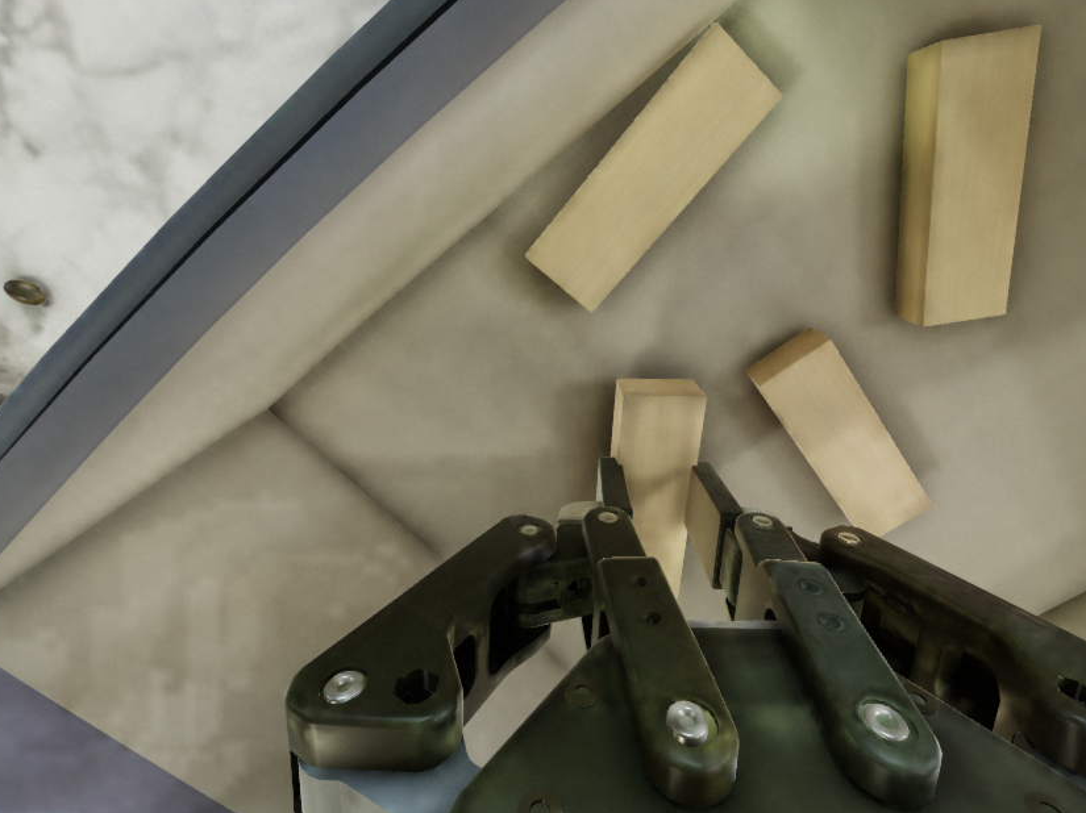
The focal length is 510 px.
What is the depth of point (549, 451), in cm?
18.1
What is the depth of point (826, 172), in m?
0.15
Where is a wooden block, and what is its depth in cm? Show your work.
Location: (603, 245)
Opposite edges: (556, 282), (749, 58)
Size in pixels = √((749 - 556)² + (282 - 58)²) = 296 px
Real size ≈ 7.6 cm
Depth = focal length · real size / size in pixels = 510 · 7.6 / 296 = 13.1 cm
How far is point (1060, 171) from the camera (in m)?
0.15
